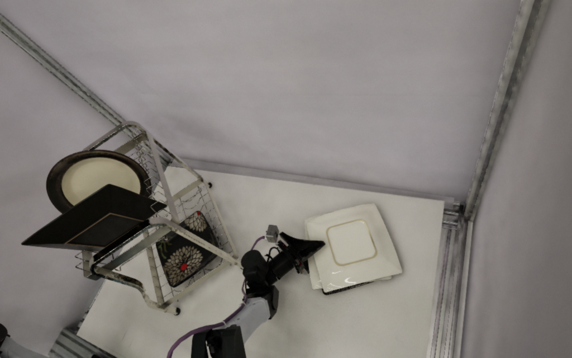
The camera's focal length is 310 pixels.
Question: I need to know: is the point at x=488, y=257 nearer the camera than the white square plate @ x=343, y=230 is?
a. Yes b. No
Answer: a

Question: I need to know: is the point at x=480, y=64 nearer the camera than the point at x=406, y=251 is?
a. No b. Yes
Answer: b

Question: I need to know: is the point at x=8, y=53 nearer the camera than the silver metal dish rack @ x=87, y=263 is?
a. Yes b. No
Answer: b

